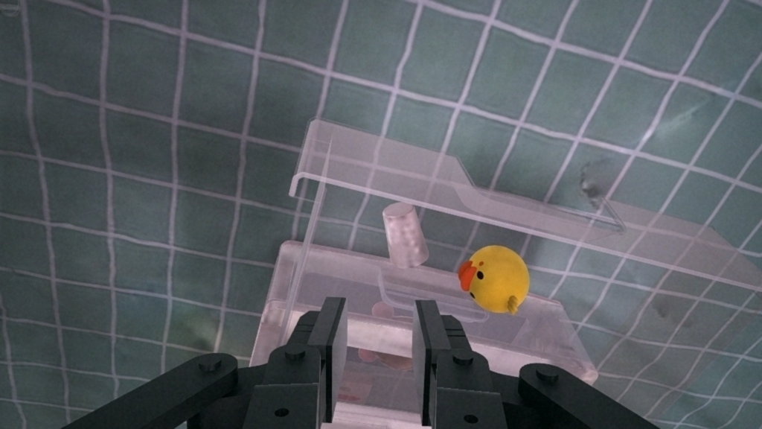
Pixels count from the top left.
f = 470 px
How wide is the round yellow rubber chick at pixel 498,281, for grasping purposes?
3.2 cm

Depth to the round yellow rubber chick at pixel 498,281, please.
22.0 cm

